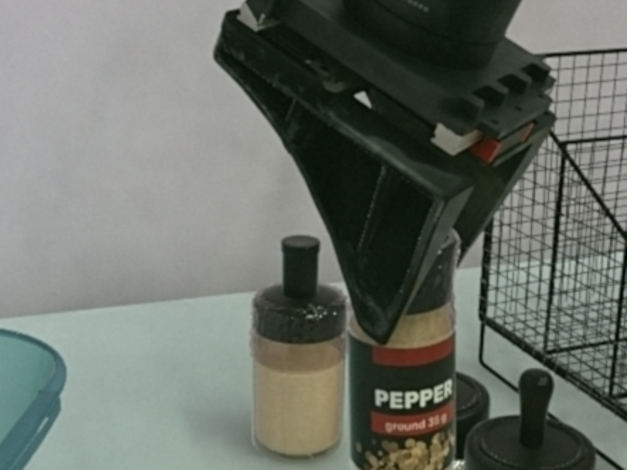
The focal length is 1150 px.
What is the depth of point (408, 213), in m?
0.391
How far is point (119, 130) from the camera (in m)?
0.942
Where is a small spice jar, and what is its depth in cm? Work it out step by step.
Location: (418, 390)
Edge pixels: (348, 412), (455, 412)
Size in the image = 455 − 348 = 107 px
Physical size ≈ 4.1 cm
Depth = focal length × physical size / size in the image = 1150 × 4.1 / 107 = 44.1 cm
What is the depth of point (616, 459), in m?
0.745
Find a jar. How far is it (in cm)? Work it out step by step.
Location: (314, 423)
Edge pixels: (252, 410), (345, 411)
Size in the image = √((345 − 252)² + (411 − 410)²) = 93 px
Physical size ≈ 6.0 cm
Depth = focal length × physical size / size in the image = 1150 × 6.0 / 93 = 74.2 cm
